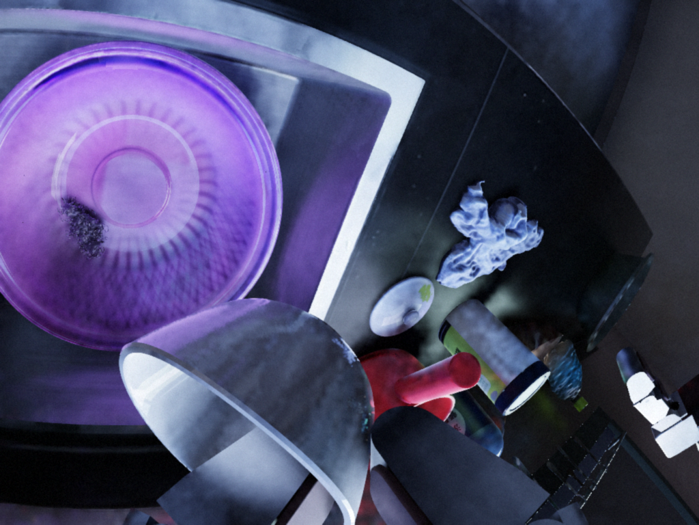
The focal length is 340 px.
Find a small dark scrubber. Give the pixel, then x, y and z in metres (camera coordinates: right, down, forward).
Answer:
[89, 233], at (-0.328, -0.037, 0.337)

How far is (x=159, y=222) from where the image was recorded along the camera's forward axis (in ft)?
1.30

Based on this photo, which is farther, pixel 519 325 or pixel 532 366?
pixel 519 325

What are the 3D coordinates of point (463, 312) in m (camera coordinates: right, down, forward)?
(0.159, 0.070, 0.451)

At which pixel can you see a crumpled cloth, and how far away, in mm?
(495,225), 346 mm

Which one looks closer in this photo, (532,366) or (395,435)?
(395,435)

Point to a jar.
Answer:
(505, 364)

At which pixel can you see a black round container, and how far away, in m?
(592, 312), 0.747 m

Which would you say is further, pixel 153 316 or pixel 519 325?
pixel 519 325

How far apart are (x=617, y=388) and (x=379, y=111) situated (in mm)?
1392

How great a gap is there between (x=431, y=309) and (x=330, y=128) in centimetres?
26.3

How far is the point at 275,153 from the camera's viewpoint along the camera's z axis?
0.32 meters

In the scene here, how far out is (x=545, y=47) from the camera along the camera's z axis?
120.2 cm

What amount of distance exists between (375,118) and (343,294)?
0.574 ft

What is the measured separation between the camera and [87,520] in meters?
0.22

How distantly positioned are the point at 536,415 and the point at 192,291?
81.3 cm

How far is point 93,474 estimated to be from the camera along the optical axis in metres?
0.27

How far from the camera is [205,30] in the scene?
159 mm

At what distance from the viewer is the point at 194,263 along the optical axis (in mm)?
413

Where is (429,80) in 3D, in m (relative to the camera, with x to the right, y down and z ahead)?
(0.066, -0.151, 0.247)

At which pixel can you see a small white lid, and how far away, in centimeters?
(390, 312), 37.3 centimeters

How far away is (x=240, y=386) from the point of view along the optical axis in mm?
71
